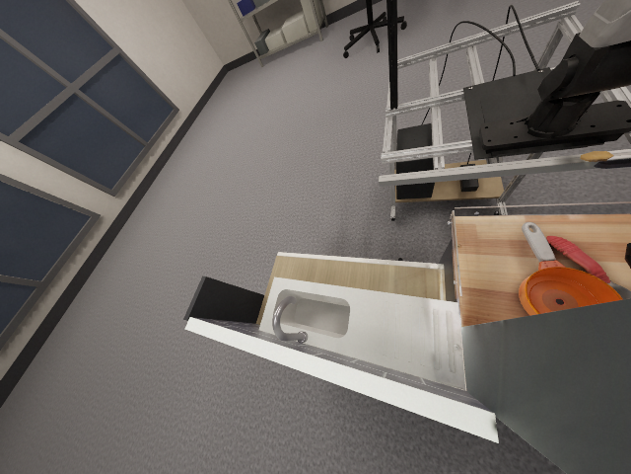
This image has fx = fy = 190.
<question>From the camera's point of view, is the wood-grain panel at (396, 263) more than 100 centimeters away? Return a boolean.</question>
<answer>false</answer>
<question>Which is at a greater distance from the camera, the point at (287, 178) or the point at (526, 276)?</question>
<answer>point at (287, 178)</answer>
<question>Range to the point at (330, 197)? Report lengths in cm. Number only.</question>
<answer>129.7</answer>
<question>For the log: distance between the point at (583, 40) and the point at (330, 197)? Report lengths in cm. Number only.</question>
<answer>107.2</answer>
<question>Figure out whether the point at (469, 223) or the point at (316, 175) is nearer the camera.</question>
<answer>point at (469, 223)</answer>
